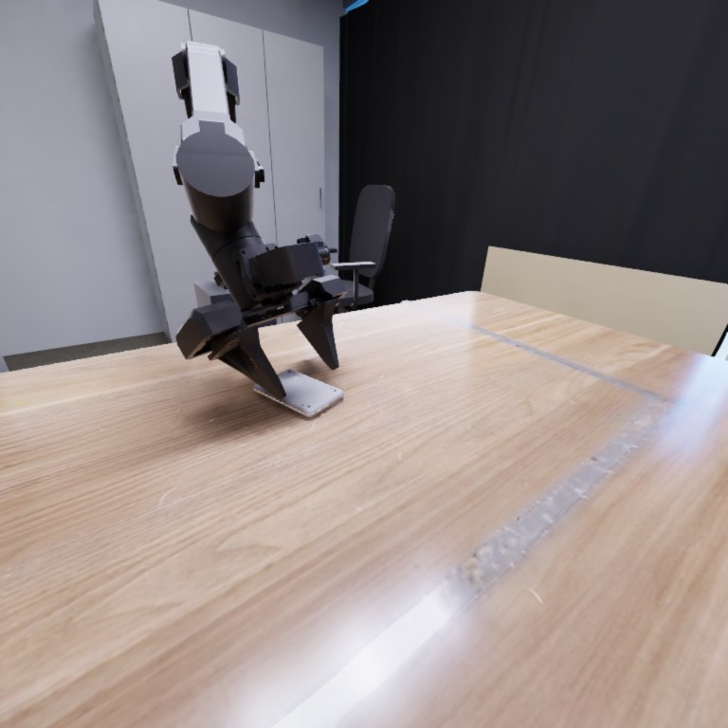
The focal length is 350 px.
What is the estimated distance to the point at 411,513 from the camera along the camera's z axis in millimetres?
250

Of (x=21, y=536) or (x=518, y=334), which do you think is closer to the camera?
(x=21, y=536)

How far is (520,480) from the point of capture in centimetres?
28.4

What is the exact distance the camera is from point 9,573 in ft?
0.663

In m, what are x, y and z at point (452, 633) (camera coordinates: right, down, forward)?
(0.046, 0.139, 0.183)

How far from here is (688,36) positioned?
4.048ft

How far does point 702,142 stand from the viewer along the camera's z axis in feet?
4.192

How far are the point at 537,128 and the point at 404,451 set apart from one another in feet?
6.690

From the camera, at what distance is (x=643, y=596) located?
203mm

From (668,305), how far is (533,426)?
155.0 centimetres

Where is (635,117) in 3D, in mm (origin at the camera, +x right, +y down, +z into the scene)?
(1085, -987, 1416)

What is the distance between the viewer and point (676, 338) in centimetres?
144.1

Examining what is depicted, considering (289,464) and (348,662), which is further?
(289,464)

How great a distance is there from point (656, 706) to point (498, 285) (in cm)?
207.2

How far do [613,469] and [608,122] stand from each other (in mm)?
1816

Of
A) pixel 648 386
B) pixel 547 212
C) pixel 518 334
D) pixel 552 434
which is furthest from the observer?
pixel 547 212

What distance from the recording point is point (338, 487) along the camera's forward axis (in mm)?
269

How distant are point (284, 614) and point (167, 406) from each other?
250 millimetres

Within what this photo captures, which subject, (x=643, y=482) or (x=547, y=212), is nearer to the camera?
(x=643, y=482)

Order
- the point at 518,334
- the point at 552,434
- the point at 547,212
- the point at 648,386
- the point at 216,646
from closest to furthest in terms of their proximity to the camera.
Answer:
the point at 216,646 → the point at 552,434 → the point at 648,386 → the point at 518,334 → the point at 547,212

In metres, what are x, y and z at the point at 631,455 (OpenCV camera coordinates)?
(0.239, 0.082, 0.317)

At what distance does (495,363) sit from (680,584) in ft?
0.987

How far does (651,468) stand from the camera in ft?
0.990
